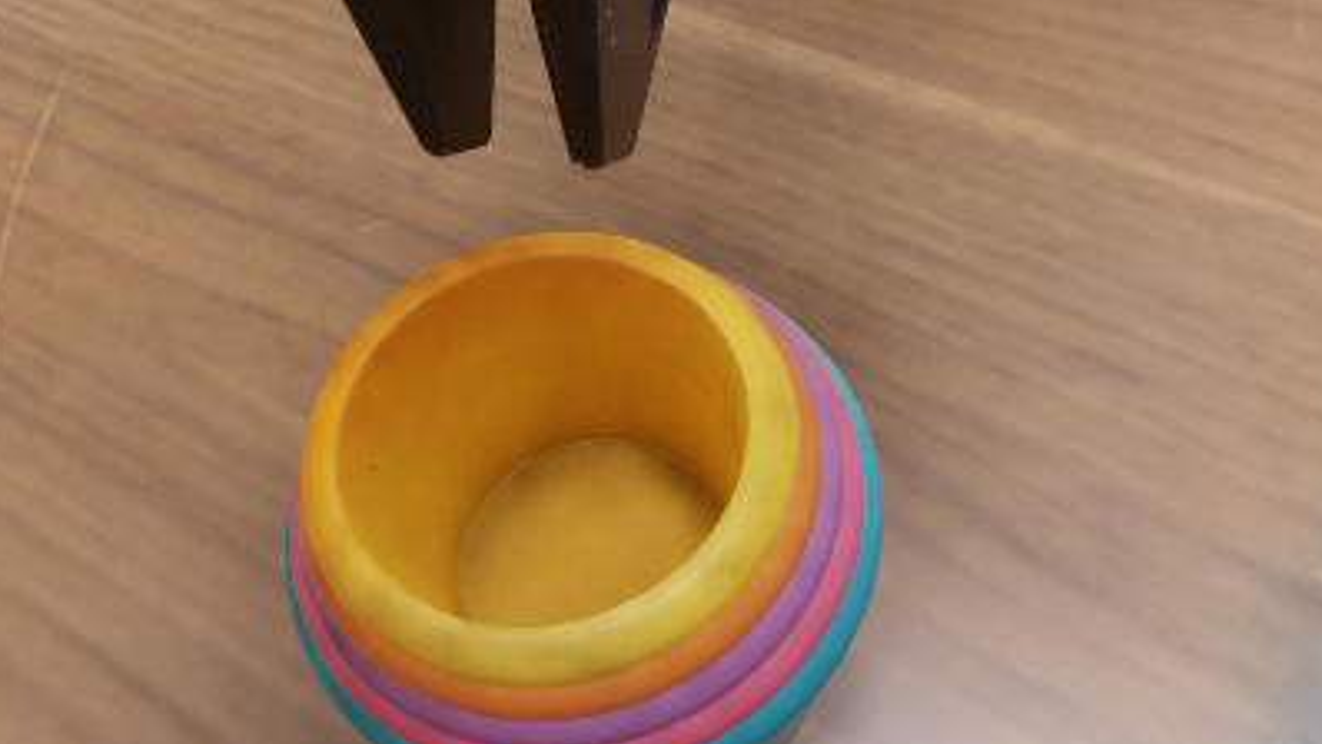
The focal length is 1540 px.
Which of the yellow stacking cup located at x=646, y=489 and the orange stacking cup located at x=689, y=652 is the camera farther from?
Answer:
The yellow stacking cup.
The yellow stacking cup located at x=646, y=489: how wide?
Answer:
Approx. 5.6cm.
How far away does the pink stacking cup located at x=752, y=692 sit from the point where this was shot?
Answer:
Approx. 16.5cm.
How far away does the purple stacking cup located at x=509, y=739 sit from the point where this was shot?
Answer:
Approx. 16.5cm.
